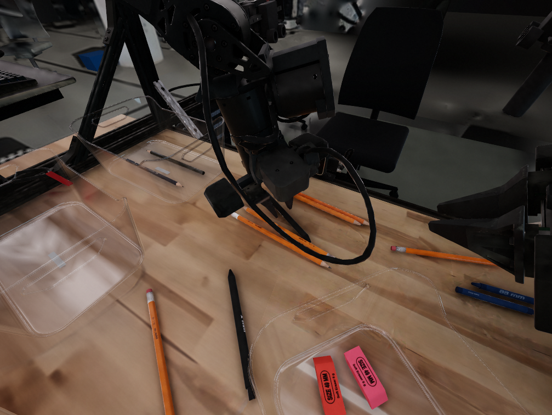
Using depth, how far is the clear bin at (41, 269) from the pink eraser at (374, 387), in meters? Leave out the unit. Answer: 0.334
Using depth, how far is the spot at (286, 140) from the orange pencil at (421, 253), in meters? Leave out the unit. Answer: 2.066
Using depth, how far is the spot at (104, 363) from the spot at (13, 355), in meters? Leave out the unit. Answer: 0.104
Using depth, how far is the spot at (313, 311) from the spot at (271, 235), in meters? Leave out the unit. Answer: 0.125
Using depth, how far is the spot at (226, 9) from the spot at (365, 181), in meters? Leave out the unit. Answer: 1.574
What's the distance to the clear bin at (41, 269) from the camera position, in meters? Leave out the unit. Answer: 0.222
